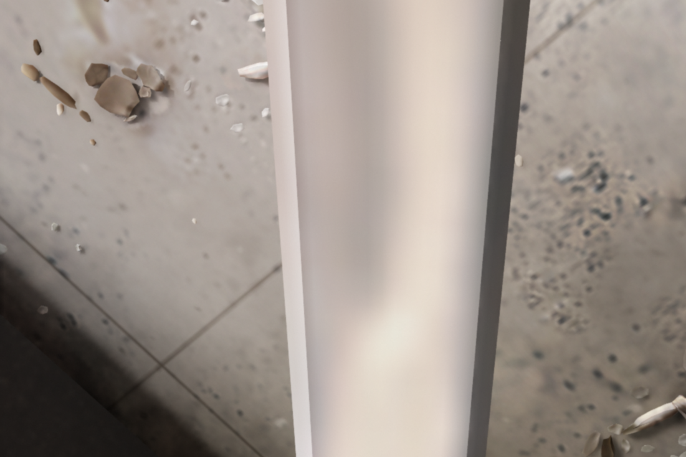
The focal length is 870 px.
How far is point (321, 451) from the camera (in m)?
0.029
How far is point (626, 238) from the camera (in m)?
0.413
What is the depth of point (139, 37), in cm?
40.6
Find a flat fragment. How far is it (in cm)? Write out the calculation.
Location: (119, 103)
Endpoints: (101, 84), (134, 106)
Size in the image = sqrt((134 - 101)^2 + (106 - 84)^2) = 40 px
True size: about 1.8 cm
Depth = focal length * true size / size in the image = 870 * 1.8 / 40 = 39.1 cm
